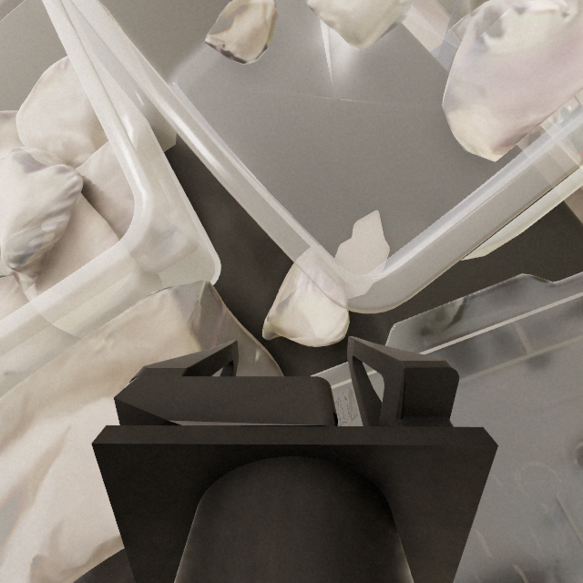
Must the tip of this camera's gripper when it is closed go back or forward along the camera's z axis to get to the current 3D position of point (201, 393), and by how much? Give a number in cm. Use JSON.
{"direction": "back", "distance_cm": 8.6}

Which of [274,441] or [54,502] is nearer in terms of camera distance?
[274,441]

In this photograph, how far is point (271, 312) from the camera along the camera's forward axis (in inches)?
8.55

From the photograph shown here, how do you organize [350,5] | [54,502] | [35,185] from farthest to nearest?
[350,5] → [35,185] → [54,502]

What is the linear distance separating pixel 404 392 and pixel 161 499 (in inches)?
3.25

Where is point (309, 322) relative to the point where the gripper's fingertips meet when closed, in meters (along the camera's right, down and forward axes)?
(0.013, -0.013, 0.028)

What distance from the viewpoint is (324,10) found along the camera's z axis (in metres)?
0.255

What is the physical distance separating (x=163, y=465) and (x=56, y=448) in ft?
0.575

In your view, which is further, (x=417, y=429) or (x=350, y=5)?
(x=350, y=5)

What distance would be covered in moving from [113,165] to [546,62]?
31.9 centimetres

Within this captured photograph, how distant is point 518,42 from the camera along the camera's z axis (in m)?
0.161

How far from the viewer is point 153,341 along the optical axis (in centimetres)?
19.7

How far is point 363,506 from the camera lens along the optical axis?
0.207 ft

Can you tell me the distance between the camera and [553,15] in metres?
0.152

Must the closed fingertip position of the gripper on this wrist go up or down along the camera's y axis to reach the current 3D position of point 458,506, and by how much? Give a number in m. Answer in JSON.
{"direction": "down", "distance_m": 0.024}

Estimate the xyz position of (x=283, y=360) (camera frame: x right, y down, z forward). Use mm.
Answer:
(-7, 64, 255)

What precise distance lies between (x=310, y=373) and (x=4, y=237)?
252mm

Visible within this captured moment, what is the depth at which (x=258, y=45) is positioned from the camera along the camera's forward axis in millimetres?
279

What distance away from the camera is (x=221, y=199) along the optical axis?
0.954 ft

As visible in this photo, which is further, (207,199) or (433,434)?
(207,199)

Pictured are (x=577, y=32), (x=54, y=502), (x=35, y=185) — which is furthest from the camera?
(x=35, y=185)

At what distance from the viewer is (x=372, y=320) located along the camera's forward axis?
244 millimetres

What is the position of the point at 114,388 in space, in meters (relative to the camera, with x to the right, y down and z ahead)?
(-0.126, 0.069, 0.194)

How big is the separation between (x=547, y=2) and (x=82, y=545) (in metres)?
0.434

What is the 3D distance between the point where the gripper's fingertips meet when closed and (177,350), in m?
0.084

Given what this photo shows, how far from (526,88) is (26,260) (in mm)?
346

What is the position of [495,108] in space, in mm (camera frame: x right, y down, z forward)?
(140, -126, 188)
